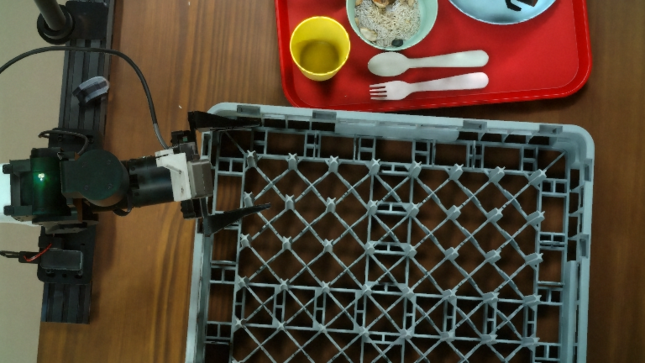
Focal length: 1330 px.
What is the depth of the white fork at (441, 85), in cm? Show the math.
True size ≈ 13.5 cm
Endpoints: (387, 91), (488, 80)
Size in the image = √((488 − 387)² + (91 − 80)²) = 102 px
Depth = focal length × true size / size in the image = 1330 × 13.5 / 102 = 176.0 cm
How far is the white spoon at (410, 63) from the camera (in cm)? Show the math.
True size ≈ 15.8 cm
Endpoints: (368, 64), (487, 62)
Size in the image = √((487 − 368)² + (64 − 62)²) = 119 px
Depth = focal length × true size / size in the image = 1330 × 15.8 / 119 = 176.6 cm
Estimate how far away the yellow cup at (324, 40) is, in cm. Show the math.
True size ≈ 7.8 cm
Endpoints: (298, 67), (341, 25)
Size in the image = √((341 − 298)² + (67 − 25)²) = 60 px
Depth = focal length × true size / size in the image = 1330 × 7.8 / 60 = 172.9 cm
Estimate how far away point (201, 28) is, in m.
1.784
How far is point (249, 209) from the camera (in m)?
1.535
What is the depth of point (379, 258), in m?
1.745
